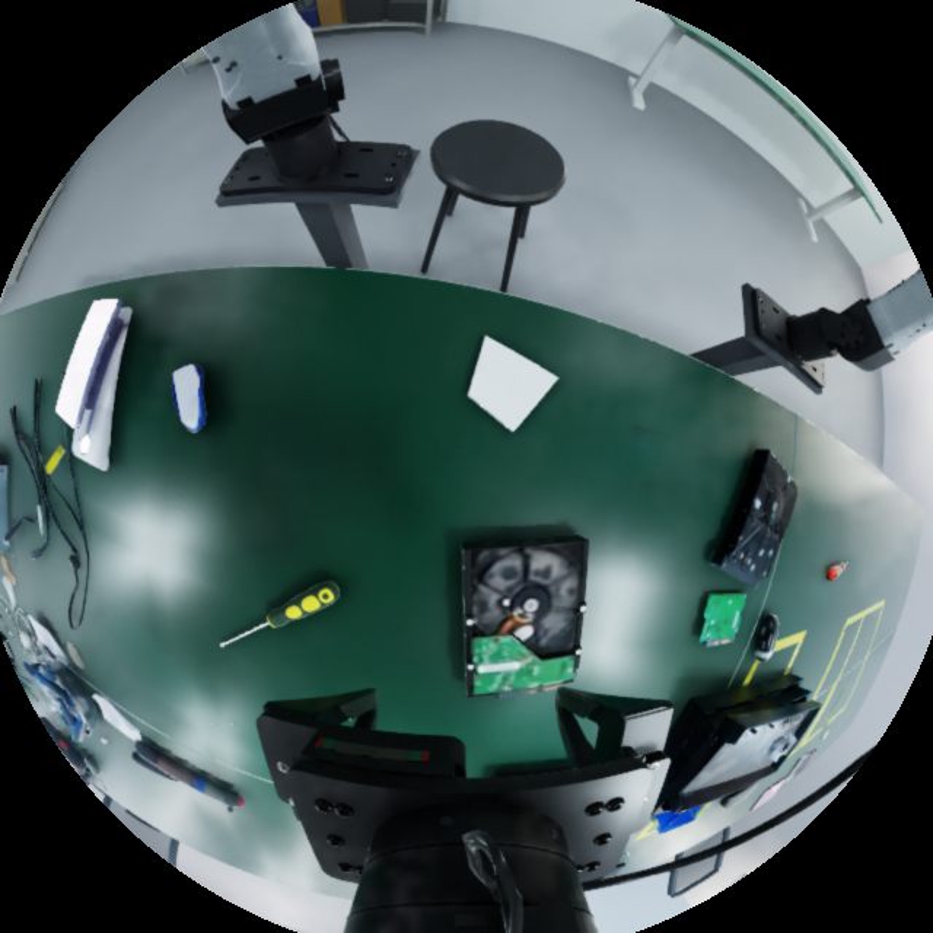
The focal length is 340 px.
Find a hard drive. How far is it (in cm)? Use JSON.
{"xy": [550, 575], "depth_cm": 25.5}
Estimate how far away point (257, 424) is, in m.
0.248
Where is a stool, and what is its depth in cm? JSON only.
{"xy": [458, 159], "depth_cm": 53.1}
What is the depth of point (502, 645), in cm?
25.0
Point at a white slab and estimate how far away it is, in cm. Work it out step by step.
Position in the image: (518, 391)
Endpoints: (476, 365), (535, 405)
Size in the image = sqrt((535 - 476)^2 + (405 - 365)^2) = 71 px
Physical size ≈ 5.6 cm
Distance from the camera = focal length * physical size / size in the image = 340 * 5.6 / 71 = 26.8 cm
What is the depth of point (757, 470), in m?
0.291
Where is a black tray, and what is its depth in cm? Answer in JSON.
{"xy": [735, 729], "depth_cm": 22.4}
